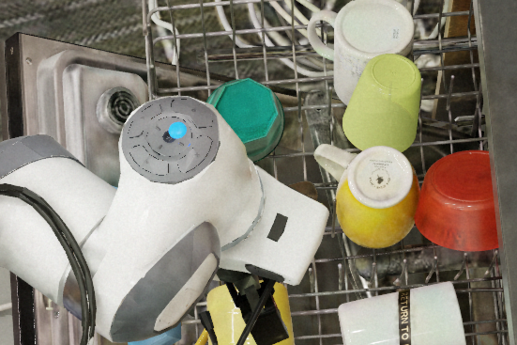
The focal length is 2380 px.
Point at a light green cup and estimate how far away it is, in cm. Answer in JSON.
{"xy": [375, 119], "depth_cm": 238.6}
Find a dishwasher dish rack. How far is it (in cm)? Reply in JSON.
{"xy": [384, 268], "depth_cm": 247.1}
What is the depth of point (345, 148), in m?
2.52
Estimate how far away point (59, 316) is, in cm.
247.7
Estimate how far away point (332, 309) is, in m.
2.43
